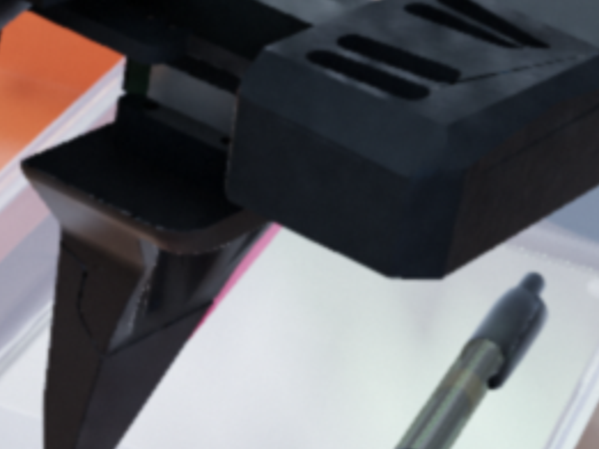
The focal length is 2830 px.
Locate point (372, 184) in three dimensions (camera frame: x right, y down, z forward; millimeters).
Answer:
(9, -5, 363)

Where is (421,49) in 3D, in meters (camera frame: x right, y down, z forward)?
(0.016, -0.024, 0.382)

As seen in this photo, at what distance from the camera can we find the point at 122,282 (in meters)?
0.41

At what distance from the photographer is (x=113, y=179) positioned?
0.40m

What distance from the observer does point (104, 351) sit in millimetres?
423

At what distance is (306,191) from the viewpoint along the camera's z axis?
14.57 inches

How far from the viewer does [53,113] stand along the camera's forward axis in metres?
0.69

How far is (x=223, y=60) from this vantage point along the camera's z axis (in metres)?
0.40

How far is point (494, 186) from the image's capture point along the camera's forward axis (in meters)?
0.37

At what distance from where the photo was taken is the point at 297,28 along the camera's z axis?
15.43 inches

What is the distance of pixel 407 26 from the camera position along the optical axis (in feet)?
1.27
